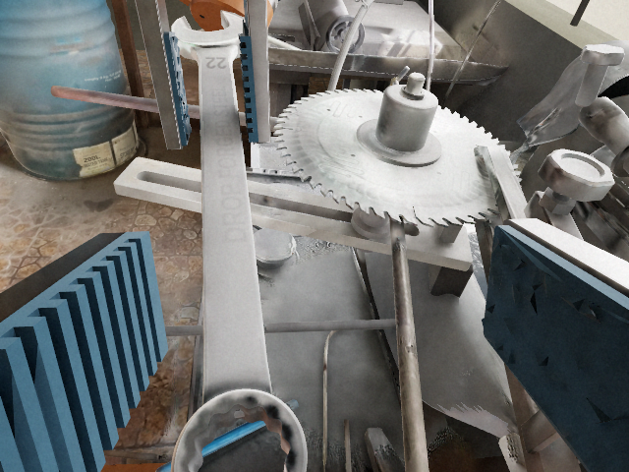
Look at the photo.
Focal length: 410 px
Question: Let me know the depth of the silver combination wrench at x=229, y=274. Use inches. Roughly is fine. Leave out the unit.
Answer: 5

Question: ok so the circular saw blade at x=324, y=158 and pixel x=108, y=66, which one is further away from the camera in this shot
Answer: pixel x=108, y=66

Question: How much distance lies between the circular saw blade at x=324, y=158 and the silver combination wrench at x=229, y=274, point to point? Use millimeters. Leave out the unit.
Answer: 209

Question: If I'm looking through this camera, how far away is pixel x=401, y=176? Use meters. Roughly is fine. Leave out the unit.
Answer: 0.32

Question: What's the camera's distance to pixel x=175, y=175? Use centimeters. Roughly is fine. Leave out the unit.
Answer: 44

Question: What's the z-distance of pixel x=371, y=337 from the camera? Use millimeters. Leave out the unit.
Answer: 538

